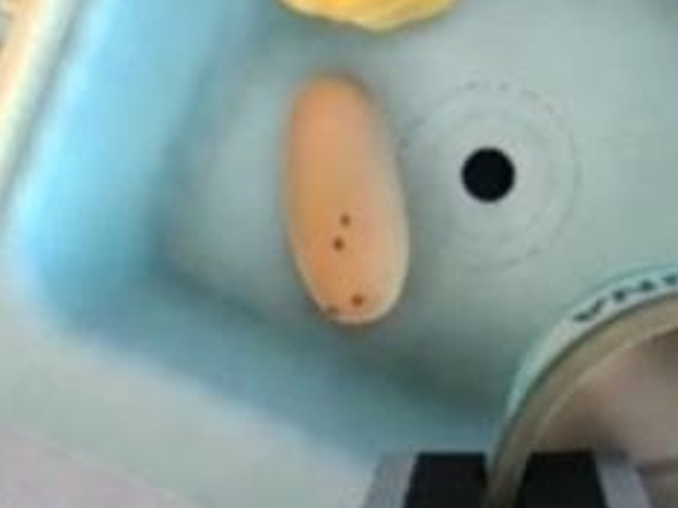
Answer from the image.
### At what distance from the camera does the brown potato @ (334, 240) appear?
17.4 cm

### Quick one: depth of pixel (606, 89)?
17.3 cm

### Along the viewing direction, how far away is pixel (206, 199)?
21.7 cm

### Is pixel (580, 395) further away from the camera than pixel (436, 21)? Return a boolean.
False

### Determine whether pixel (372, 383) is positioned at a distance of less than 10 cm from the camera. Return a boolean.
False

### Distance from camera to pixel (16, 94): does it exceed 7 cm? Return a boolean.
True

